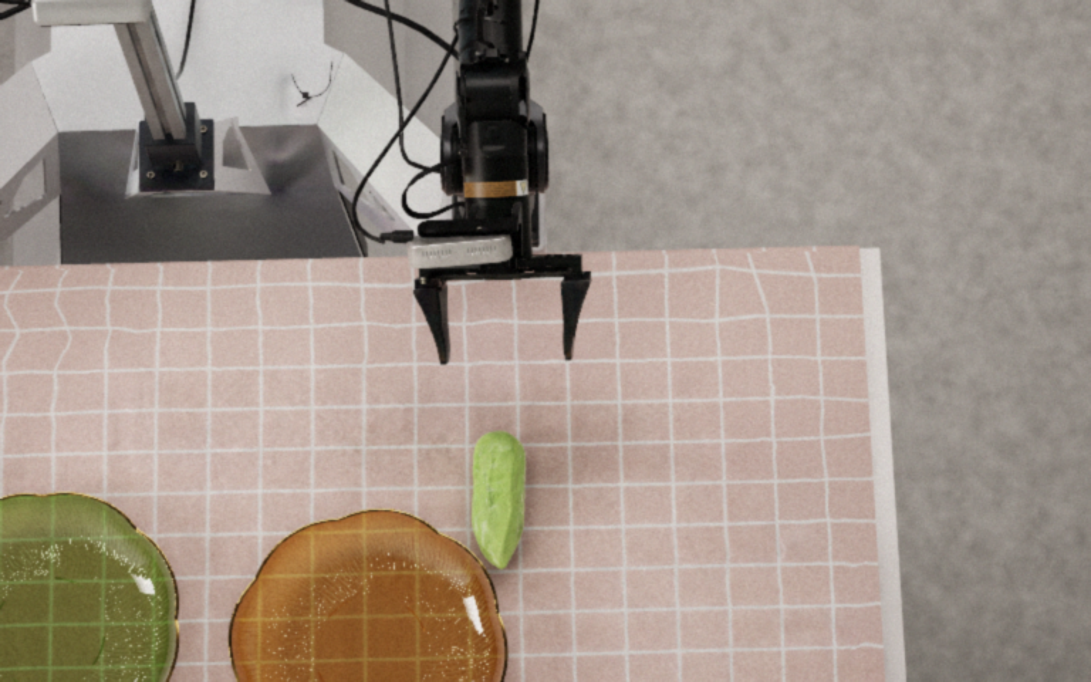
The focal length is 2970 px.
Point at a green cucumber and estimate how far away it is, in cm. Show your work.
Location: (490, 513)
Edge pixels: (496, 566), (500, 430)
Apparent size = sqrt((500 - 496)^2 + (566 - 430)^2) = 136 px
Actual size: about 12.5 cm
Distance from the camera = focal length * actual size / apparent size = 2970 * 12.5 / 136 = 273.0 cm
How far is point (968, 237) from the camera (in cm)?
358.4
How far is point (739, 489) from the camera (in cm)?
273.0
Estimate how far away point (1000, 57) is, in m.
3.646
